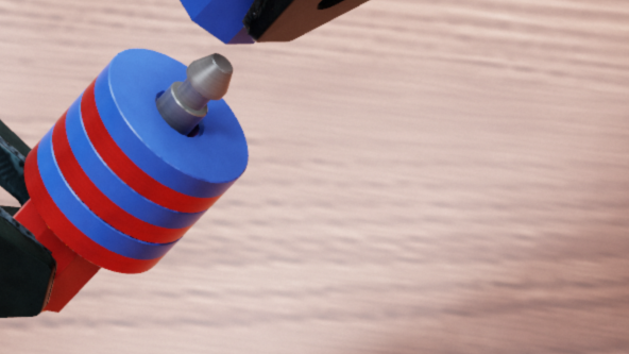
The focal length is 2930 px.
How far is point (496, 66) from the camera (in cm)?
87.1
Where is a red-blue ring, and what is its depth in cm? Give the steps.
Location: (146, 153)
Edges: (99, 73), (227, 189)
Size in the image = √((227 - 99)² + (189 - 73)²) = 173 px
Physical size ≈ 3.8 cm
Distance from the camera = focal length × physical size / size in the image = 2930 × 3.8 / 173 = 64.4 cm
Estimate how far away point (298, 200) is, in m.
0.84
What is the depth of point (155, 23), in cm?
88.5
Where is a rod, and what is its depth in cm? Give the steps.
Location: (210, 73)
Edges: (166, 123), (227, 58)
Size in the image = √((227 - 166)² + (123 - 58)²) = 89 px
Physical size ≈ 1.9 cm
Distance from the camera = focal length × physical size / size in the image = 2930 × 1.9 / 89 = 62.6 cm
